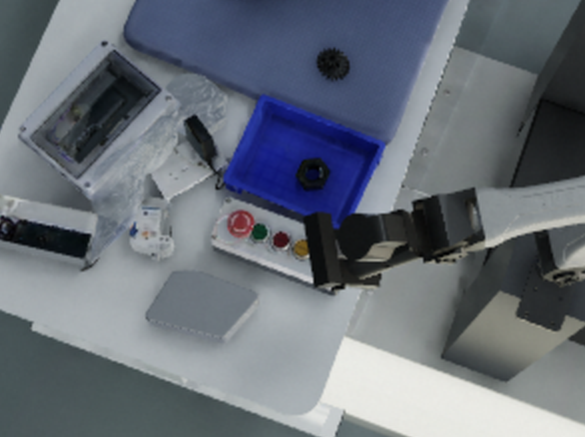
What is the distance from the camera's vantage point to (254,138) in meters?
2.02

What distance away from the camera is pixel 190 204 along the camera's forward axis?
2015 millimetres

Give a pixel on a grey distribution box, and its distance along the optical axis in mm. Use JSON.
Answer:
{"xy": [74, 136], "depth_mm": 1934}

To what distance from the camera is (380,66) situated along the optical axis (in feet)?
6.66

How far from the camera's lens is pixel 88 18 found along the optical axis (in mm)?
2086

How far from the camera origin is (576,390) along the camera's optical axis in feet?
8.76

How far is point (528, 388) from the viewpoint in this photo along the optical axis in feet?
8.76

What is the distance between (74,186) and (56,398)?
829 millimetres

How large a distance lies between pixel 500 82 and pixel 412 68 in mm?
839

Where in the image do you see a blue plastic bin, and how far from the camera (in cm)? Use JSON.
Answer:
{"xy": [258, 162], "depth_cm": 203.0}

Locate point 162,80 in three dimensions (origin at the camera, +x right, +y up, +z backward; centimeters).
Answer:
(-20.1, 21.4, -206.3)

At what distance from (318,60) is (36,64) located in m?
0.44

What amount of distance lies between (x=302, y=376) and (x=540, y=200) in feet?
1.75

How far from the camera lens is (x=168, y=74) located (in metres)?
2.07

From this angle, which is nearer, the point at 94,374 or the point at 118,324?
the point at 118,324

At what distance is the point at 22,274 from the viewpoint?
1.98 meters

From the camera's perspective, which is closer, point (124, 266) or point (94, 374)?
point (124, 266)

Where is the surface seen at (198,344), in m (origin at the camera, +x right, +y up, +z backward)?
(-0.138, -0.185, -1.964)
